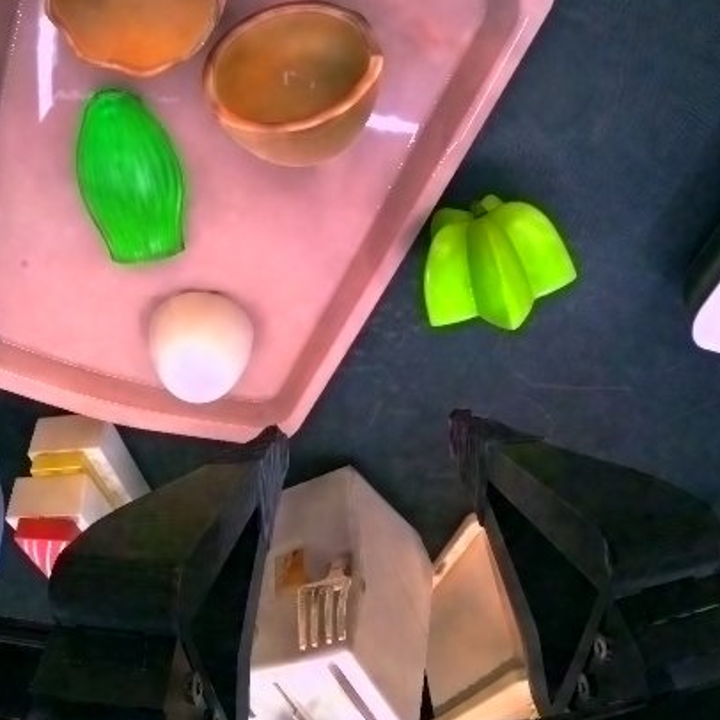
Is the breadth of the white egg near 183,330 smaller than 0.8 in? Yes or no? No
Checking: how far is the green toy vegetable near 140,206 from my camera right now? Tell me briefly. Maybe 6.2 in.
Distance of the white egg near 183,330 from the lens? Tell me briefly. Approximately 7.3 in.
